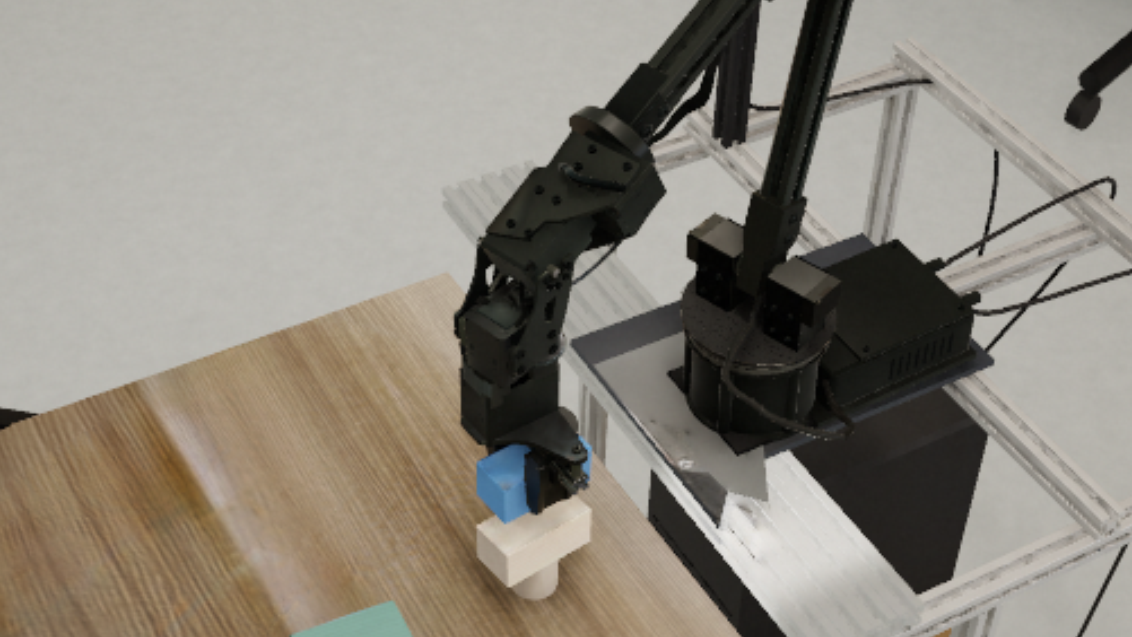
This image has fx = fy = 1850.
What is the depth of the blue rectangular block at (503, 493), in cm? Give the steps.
Real span ≈ 4.0 cm
Endpoints: (503, 449), (503, 521)
Span in the image = 521 - 449 = 72 px
Depth = focal length * real span / span in the image = 1850 * 4.0 / 72 = 102.8 cm
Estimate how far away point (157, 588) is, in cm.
111.2
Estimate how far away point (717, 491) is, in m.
1.18
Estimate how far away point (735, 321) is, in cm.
118.6
